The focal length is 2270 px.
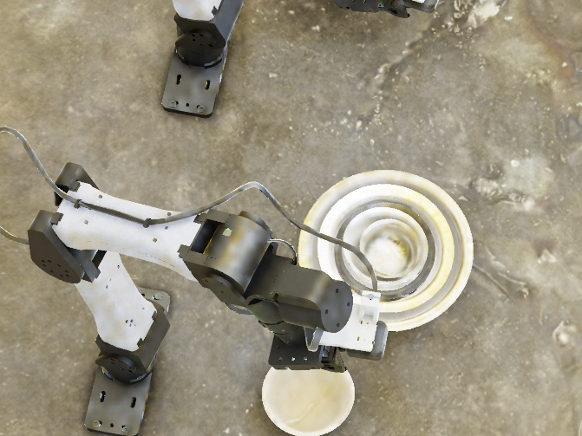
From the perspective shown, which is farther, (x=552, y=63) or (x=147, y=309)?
(x=552, y=63)

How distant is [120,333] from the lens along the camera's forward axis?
2.733m

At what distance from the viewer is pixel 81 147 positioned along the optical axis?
3.037 m

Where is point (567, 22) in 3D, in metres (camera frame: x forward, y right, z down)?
(3.111, 0.380, -0.268)

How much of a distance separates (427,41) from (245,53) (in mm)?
249

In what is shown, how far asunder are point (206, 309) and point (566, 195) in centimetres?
50.2

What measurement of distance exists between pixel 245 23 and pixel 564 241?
53.2 cm

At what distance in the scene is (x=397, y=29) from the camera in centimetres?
310.8

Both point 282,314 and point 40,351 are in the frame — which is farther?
point 40,351

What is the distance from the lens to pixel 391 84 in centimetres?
307.4

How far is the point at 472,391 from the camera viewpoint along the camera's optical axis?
2.899 metres

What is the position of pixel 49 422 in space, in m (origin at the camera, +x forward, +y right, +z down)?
(2.884, -0.306, 0.259)

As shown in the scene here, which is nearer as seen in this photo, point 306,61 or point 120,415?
point 120,415

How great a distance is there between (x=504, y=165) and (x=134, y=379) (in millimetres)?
574

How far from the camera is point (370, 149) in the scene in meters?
3.035

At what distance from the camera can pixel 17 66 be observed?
308.5 cm

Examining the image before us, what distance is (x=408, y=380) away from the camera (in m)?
2.906
